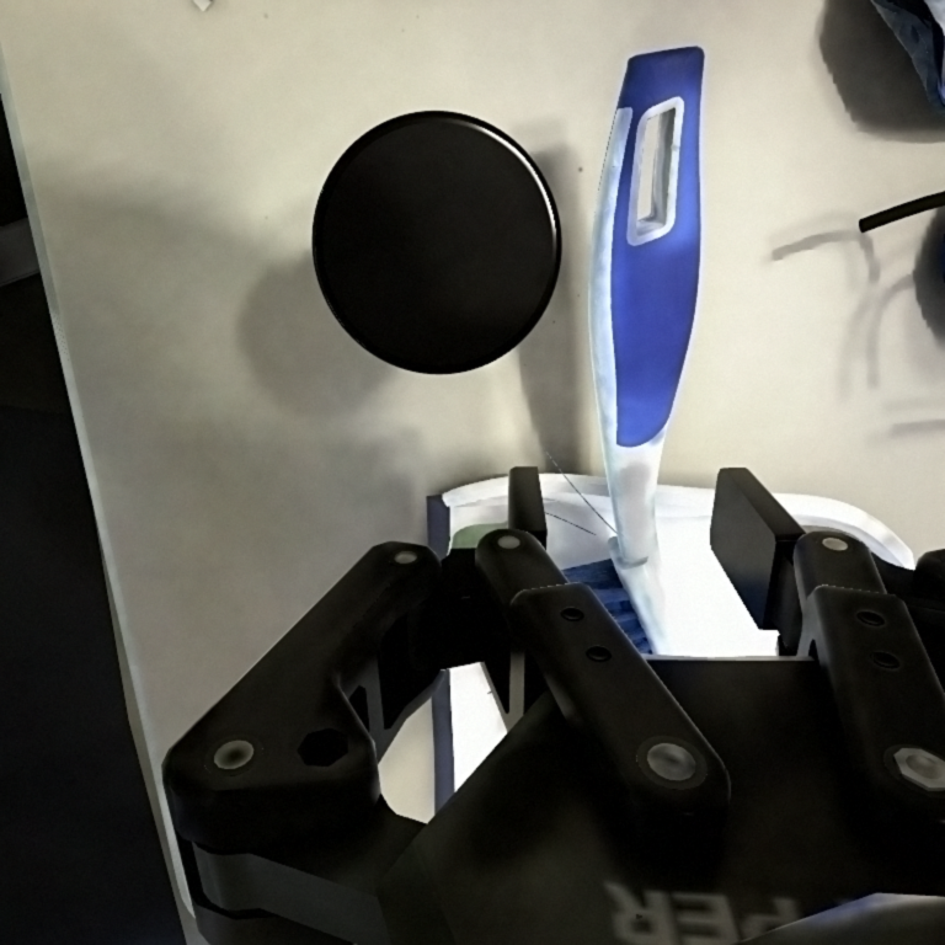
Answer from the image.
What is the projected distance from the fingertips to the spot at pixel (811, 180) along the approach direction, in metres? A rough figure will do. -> roughly 0.11 metres
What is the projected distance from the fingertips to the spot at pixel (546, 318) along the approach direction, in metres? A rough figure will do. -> roughly 0.09 metres
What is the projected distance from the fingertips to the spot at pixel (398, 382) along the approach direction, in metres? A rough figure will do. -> roughly 0.08 metres
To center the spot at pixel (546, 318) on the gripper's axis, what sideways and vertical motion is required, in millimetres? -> left 15 millimetres, then up 30 millimetres
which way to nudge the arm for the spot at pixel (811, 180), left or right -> right
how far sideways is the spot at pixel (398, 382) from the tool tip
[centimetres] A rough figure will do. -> left 7 centimetres
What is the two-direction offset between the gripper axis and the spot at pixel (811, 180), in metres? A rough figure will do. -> right 0.08 metres, then up 0.08 metres
